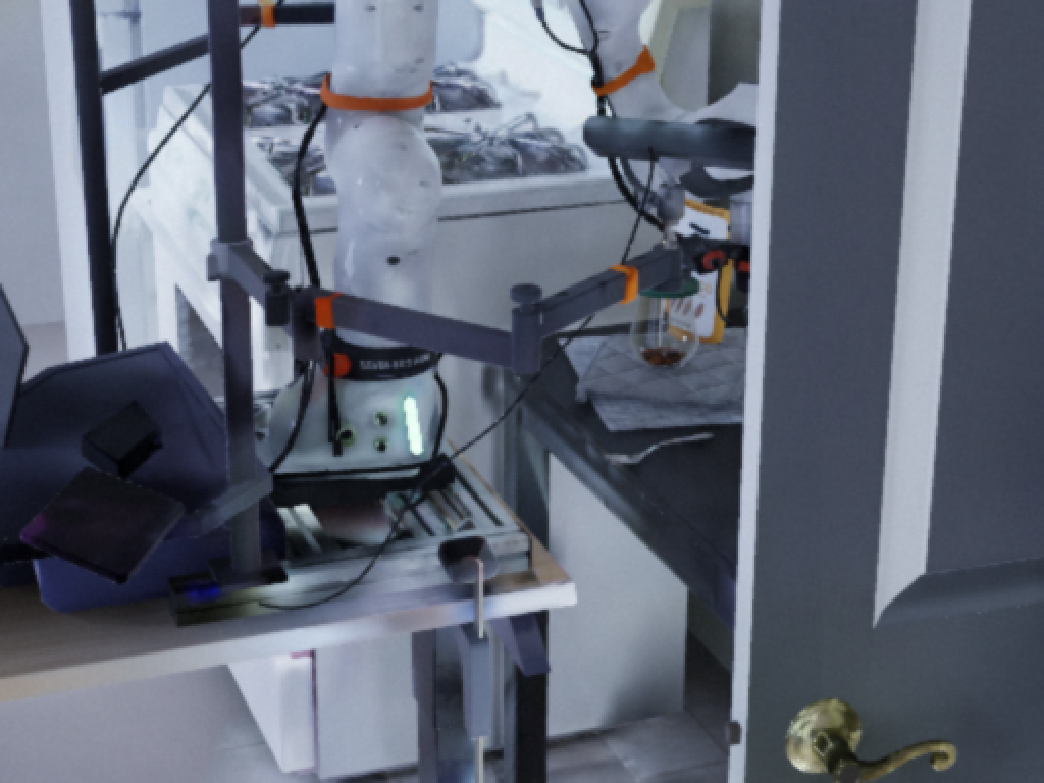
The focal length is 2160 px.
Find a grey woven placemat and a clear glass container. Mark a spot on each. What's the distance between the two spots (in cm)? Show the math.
Grey woven placemat: at (616, 406), depth: about 272.1 cm
Clear glass container: at (669, 345), depth: about 277.3 cm
Gap across the image: about 10.5 cm
Depth gap = 277.3 - 272.1 = 5.2 cm
Straight-line distance = sqrt(gap across the image^2 + depth gap^2) = sqrt(10.5^2 + 5.2^2) = 11.7 cm
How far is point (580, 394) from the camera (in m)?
2.73
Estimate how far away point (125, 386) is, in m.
2.43
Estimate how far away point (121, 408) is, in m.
2.29
